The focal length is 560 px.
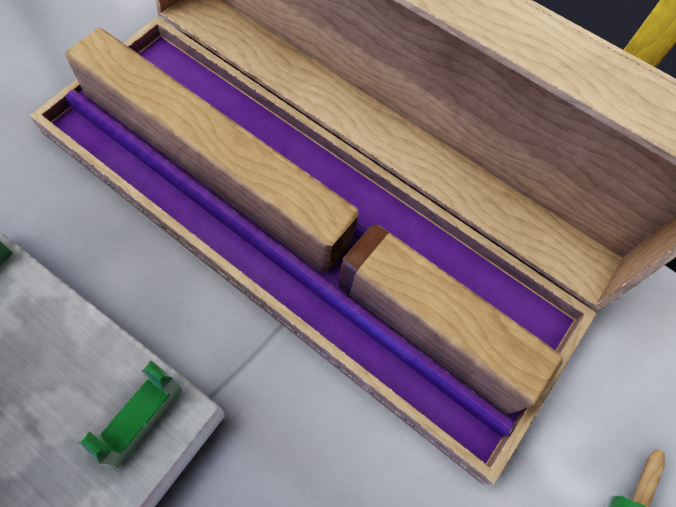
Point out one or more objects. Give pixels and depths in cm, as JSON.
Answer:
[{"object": "brown wooden bar", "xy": [212, 143], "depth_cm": 22.7}]

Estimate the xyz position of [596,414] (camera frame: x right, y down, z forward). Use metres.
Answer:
(0.106, 0.066, 0.237)

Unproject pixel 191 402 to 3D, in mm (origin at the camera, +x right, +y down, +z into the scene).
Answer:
(-53, 54, 203)

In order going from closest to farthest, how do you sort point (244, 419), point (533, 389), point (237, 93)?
point (533, 389) < point (244, 419) < point (237, 93)

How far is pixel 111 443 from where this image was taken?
7.35 inches

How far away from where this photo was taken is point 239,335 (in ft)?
0.78

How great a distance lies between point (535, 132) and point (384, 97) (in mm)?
75

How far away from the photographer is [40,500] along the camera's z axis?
0.610ft

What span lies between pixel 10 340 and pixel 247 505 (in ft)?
0.36

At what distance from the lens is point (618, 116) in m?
0.18

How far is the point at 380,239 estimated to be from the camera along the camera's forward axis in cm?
21.8

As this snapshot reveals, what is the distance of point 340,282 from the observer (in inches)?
9.12

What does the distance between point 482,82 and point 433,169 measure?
0.04 meters

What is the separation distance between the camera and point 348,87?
0.909 ft

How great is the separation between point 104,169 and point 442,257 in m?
0.16

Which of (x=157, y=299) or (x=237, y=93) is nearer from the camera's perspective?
(x=157, y=299)

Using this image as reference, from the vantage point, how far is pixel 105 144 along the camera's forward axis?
263mm

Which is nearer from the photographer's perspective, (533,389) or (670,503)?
(533,389)
